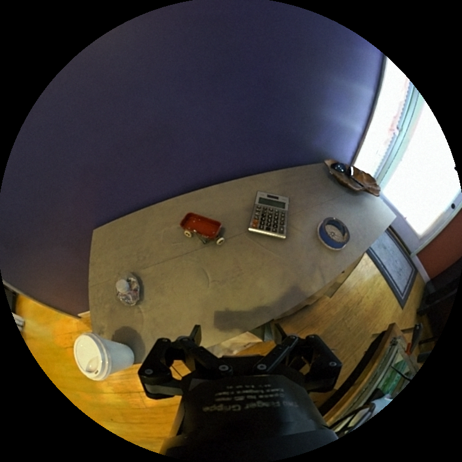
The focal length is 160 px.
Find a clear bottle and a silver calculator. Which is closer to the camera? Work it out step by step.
Clear bottle: pixel (132, 281), depth ≈ 30.8 cm
Silver calculator: pixel (272, 215), depth ≈ 43.6 cm
Compare the depths: 30.8 < 43.6
Closer: clear bottle
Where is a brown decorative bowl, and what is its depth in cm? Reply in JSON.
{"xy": [346, 180], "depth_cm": 57.4}
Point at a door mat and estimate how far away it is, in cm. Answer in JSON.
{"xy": [380, 251], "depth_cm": 118.9}
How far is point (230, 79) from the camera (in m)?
0.293
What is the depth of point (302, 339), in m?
0.121
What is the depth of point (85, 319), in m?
0.816
